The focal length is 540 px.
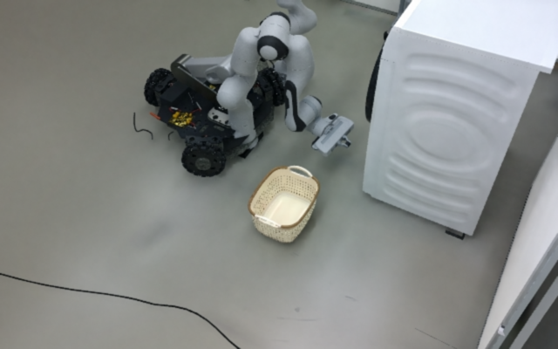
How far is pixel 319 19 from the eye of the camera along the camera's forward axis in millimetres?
3234

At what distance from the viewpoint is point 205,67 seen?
2.333 metres

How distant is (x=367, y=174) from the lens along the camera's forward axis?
2214mm

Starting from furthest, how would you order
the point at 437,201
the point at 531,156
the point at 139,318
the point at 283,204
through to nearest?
1. the point at 531,156
2. the point at 283,204
3. the point at 437,201
4. the point at 139,318

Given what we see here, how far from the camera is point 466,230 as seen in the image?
2.140 meters

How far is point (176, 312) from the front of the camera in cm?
198.9

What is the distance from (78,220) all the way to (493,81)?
1712mm

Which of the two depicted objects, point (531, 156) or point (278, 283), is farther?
point (531, 156)

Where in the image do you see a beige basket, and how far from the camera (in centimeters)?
(282, 221), 223.8 centimeters

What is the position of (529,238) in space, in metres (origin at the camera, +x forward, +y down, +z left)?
(1.584, 0.190, -0.742)

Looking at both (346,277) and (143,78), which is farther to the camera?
(143,78)

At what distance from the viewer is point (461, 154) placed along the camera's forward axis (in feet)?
6.208

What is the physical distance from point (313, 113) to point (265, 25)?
445 millimetres

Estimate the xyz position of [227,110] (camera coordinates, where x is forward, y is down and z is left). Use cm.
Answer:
(243.2, -29.1, 23.6)

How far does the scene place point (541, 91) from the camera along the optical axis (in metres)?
2.753

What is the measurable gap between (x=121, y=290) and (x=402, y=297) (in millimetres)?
1069

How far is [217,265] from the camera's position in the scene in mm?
2118

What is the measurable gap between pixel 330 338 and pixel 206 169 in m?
0.911
